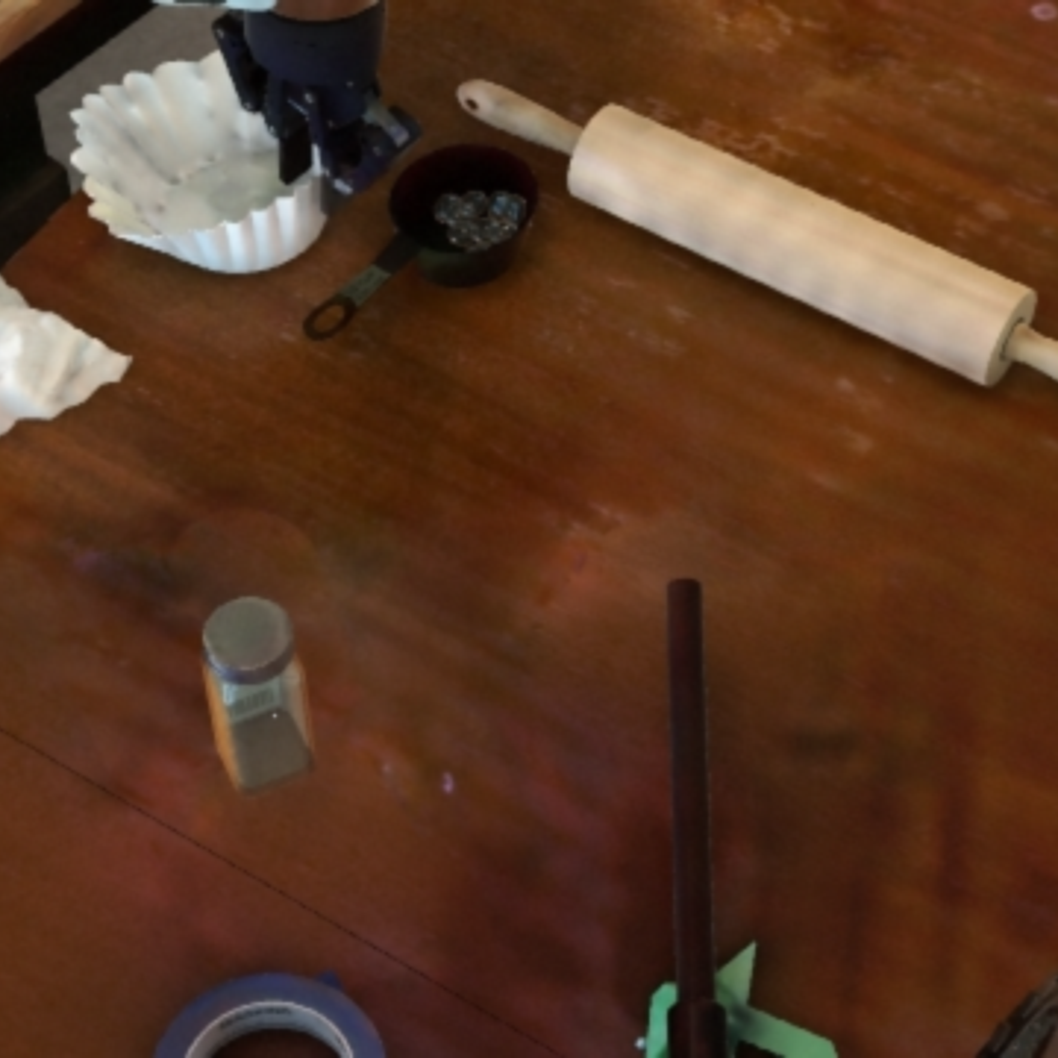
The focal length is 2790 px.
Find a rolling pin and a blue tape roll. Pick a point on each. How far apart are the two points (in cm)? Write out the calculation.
Rolling pin: pixel (877, 289), depth ~ 150.8 cm
Blue tape roll: pixel (210, 1012), depth ~ 129.6 cm
Gap in the image plane ~ 49.5 cm
Depth gap = 150.8 - 129.6 = 21.2 cm
Straight-line distance = sqrt(gap in the image plane**2 + depth gap**2) = sqrt(49.5**2 + 21.2**2) = 53.8 cm
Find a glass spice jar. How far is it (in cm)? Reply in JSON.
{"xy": [254, 750], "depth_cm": 135.8}
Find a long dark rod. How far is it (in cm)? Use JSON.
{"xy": [686, 642], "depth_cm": 136.2}
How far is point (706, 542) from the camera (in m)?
1.47
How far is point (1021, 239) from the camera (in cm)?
158.8
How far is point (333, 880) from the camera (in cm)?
136.2
